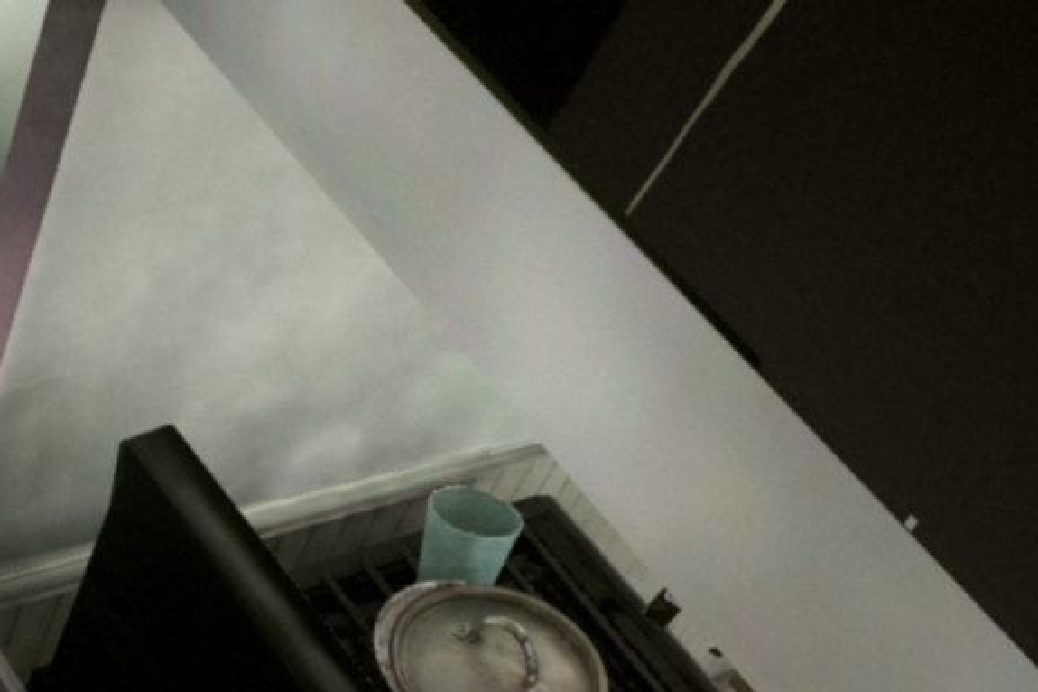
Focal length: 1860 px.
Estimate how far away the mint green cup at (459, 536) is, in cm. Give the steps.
Physical size: about 8.1 cm
Edge pixels: (424, 532), (512, 544)
Apparent size = sqrt((512 - 424)^2 + (544 - 532)^2) = 89 px
Depth = focal length * physical size / apparent size = 1860 * 8.1 / 89 = 169.3 cm
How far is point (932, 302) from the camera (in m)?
0.791
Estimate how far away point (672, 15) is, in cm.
87.1
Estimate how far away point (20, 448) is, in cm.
155.4
